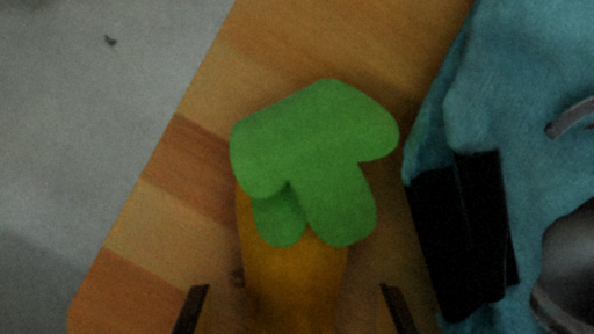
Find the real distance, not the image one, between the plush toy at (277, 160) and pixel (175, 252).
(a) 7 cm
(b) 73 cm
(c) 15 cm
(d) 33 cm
(a)
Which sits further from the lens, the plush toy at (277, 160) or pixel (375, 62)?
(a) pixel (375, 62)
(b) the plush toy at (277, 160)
(a)
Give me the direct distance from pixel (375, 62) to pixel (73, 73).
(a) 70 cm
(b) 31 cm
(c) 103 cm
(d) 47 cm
(a)
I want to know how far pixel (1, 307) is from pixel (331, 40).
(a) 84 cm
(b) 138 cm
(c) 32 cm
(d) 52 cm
(a)
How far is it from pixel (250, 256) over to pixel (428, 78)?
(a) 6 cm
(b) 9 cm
(b)
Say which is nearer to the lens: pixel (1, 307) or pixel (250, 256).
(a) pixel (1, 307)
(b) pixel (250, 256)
(b)
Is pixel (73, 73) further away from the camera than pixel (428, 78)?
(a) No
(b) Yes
(b)
